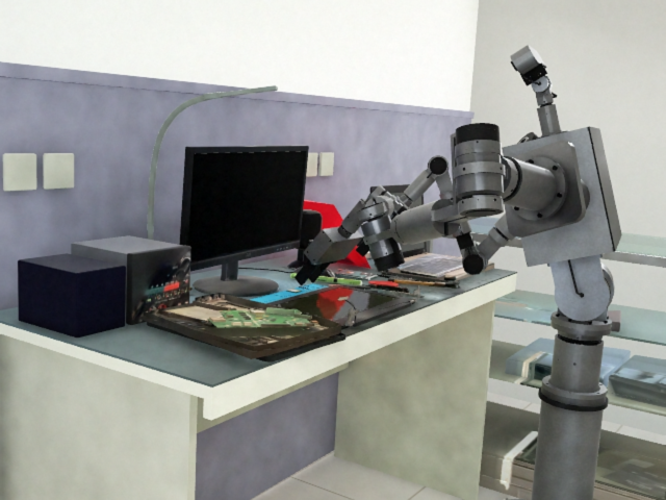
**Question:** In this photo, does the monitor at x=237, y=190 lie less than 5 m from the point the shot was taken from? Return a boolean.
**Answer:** true

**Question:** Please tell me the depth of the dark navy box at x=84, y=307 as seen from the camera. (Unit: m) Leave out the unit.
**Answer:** 1.51

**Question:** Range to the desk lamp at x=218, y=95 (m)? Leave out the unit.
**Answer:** 1.82

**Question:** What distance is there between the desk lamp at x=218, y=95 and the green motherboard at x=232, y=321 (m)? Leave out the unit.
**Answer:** 0.58

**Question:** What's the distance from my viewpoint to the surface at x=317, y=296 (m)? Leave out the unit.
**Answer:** 1.94

